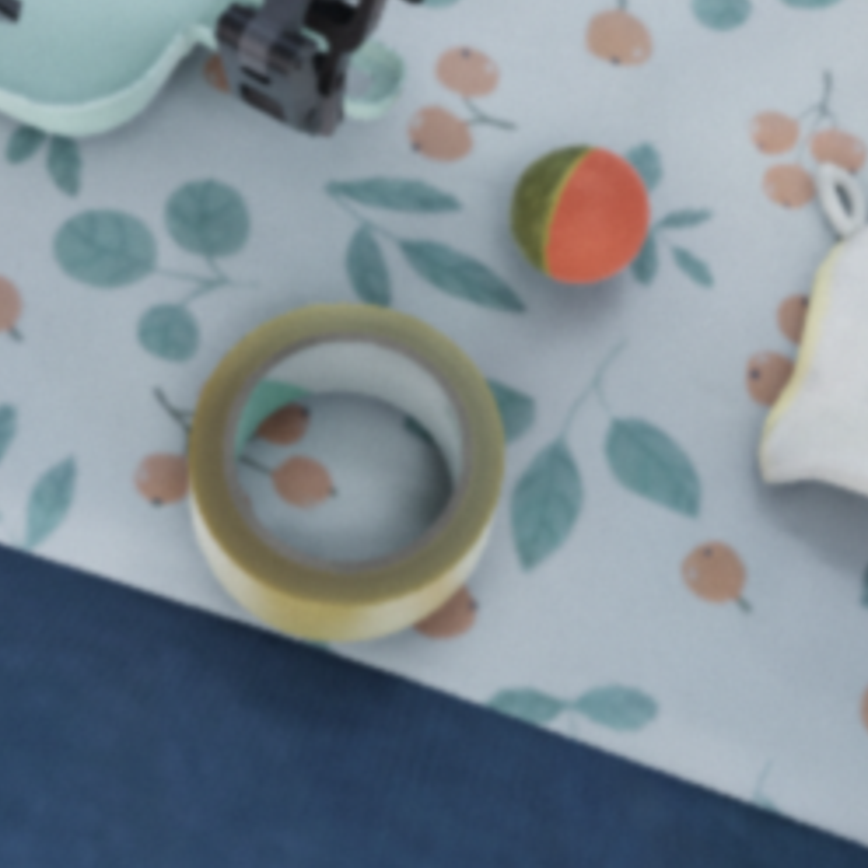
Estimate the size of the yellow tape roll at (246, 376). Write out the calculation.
Real size ~ 11.0 cm
Edge pixels: (346, 301), (346, 640)
Size in the image = 640 - 301 = 339 px
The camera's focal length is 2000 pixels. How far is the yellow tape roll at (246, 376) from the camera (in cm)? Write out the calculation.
Distance = focal length * real size / size in the image = 2000 * 11.0 / 339 = 64.9 cm
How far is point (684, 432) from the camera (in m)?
0.706
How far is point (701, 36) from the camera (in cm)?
76.6
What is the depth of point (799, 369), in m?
0.713
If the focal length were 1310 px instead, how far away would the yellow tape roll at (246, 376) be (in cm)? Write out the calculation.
Distance = focal length * real size / size in the image = 1310 * 11.0 / 339 = 42.5 cm
